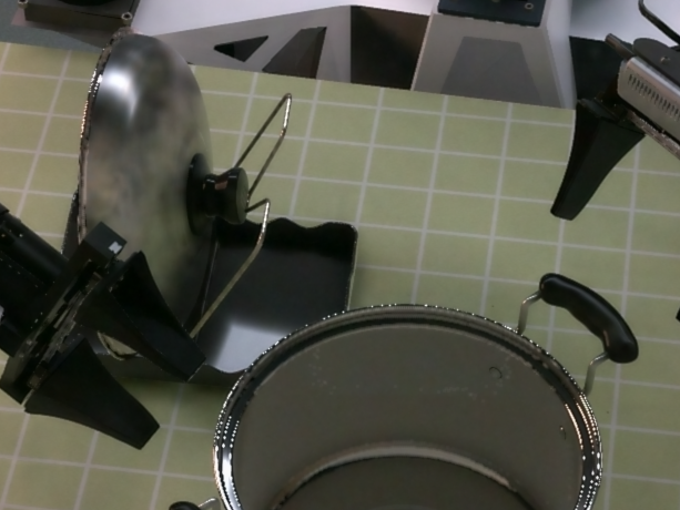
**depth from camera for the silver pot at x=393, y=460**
1.60 m

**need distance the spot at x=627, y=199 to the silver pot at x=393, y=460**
0.29 m

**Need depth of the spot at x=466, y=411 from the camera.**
1.57 m

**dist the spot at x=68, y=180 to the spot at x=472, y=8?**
0.34 m

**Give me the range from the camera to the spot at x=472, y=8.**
1.88 m

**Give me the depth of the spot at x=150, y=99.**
1.55 m

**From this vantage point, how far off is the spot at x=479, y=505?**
1.58 m

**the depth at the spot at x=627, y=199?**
1.77 m

